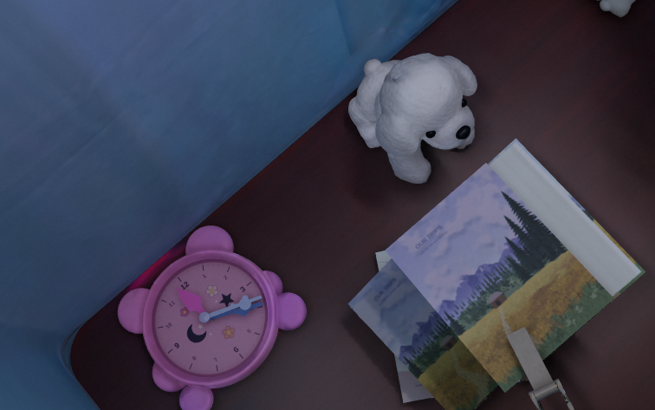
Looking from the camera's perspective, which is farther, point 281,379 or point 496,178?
point 281,379

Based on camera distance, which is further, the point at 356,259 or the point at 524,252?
the point at 356,259

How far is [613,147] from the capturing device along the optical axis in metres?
1.043

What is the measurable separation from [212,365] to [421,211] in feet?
1.045

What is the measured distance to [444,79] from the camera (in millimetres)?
889

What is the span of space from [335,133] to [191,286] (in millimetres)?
270

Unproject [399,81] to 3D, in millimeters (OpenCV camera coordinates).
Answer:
(78, -134, 893)

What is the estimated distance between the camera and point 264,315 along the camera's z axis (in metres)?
1.027

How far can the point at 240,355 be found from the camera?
1018mm

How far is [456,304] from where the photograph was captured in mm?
847

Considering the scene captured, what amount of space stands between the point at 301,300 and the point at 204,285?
0.403 ft

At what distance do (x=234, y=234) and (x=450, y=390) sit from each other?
338mm

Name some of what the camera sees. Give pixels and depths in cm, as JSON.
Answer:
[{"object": "pink clock", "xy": [189, 309], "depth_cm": 103.7}, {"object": "photo album", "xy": [463, 259], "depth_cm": 85.5}, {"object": "white plush dog", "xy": [427, 104], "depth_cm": 88.7}]

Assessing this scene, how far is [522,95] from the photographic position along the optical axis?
3.525 ft

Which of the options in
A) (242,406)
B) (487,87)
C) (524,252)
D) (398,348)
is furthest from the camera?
(487,87)

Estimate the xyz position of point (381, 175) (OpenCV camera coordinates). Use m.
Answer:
(0.070, -0.038, 1.068)

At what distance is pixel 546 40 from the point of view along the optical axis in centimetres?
109.0

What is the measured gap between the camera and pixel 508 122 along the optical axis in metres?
1.067
